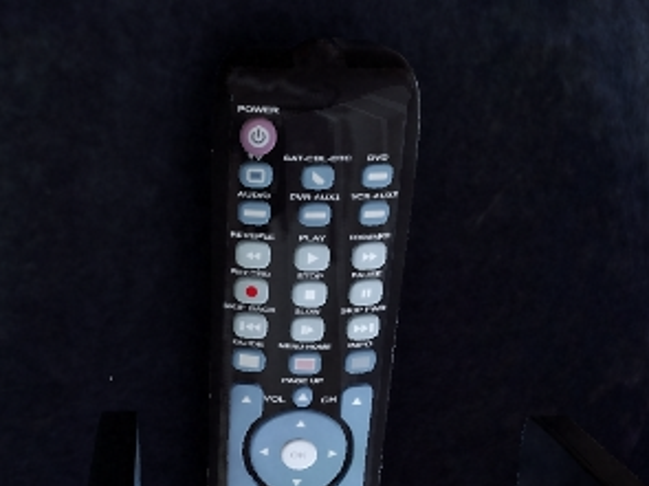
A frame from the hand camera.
What's the depth of the black remote at (333, 284) in this frame? about 225 mm
From where this photo was taken, how far away is the spot at pixel (157, 18)? about 218 mm
quick q: the spot at pixel (570, 194) under 600 mm from the cam? (yes/no) yes
